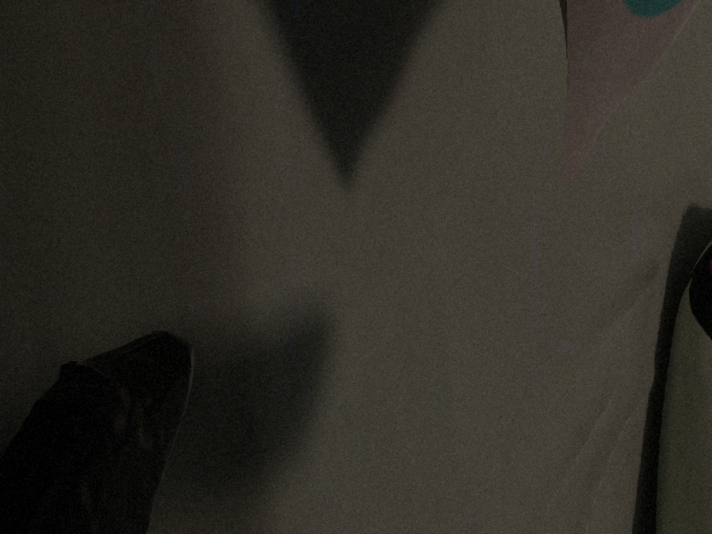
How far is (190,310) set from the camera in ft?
0.530

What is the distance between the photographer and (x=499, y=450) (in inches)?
10.01

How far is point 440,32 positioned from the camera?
0.219 metres

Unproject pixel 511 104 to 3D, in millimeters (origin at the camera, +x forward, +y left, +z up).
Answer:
(261, -51, 54)

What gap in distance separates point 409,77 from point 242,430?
3.93 inches

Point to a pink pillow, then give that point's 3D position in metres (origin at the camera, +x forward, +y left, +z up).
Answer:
(627, 54), at (0.132, -0.045, 0.035)

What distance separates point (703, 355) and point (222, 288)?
0.326 metres

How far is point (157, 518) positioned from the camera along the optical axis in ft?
0.567

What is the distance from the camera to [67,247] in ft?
0.556

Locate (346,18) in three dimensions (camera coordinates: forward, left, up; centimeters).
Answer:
(18.1, 0.2, 5.7)

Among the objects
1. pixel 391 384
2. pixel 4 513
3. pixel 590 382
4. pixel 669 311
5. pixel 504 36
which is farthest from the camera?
pixel 669 311

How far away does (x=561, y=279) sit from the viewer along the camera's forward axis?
0.994 feet

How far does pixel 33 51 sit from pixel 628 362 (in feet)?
1.015

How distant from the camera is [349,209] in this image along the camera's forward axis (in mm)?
182

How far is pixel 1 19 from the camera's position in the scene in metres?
0.166

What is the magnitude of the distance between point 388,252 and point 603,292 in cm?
18.3

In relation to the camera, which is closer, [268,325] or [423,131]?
[268,325]

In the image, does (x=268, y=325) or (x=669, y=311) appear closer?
(x=268, y=325)
